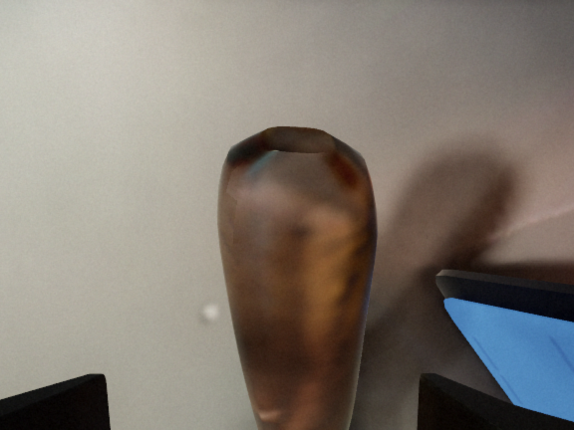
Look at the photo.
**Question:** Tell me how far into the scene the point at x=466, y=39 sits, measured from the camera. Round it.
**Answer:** 20 cm

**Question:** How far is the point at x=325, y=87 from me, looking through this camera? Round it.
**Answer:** 20 cm

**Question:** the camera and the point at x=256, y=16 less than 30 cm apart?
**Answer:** yes

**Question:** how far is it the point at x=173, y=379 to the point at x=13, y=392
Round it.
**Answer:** 5 cm

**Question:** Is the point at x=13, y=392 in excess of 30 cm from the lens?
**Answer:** no

